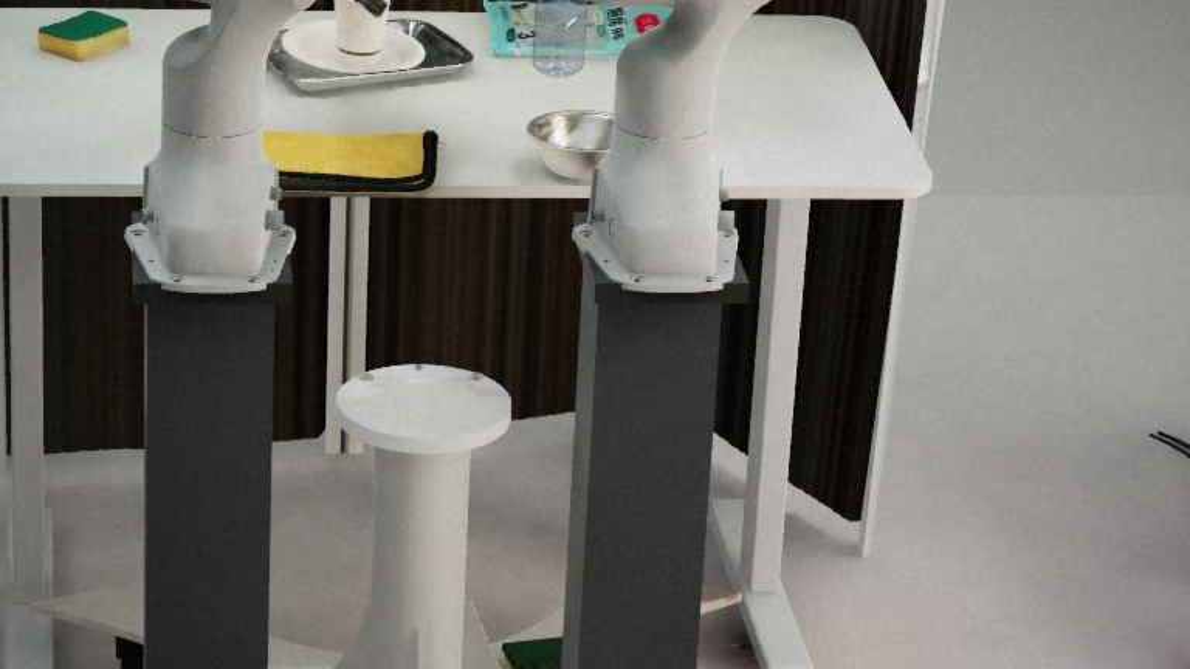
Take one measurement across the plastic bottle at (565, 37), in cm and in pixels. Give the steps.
Actual size ≈ 6.1 cm
Endpoints: (534, 36), (585, 39)
Apparent size = √((585 − 534)² + (39 − 36)²) = 51 px
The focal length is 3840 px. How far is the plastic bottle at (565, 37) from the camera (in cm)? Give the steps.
Depth = focal length × actual size / apparent size = 3840 × 6.1 / 51 = 459.3 cm
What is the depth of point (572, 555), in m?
4.52
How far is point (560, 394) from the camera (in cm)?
551.8
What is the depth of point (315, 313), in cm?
533.7
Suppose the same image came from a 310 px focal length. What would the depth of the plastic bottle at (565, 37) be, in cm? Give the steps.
Depth = focal length × actual size / apparent size = 310 × 6.1 / 51 = 37.1 cm
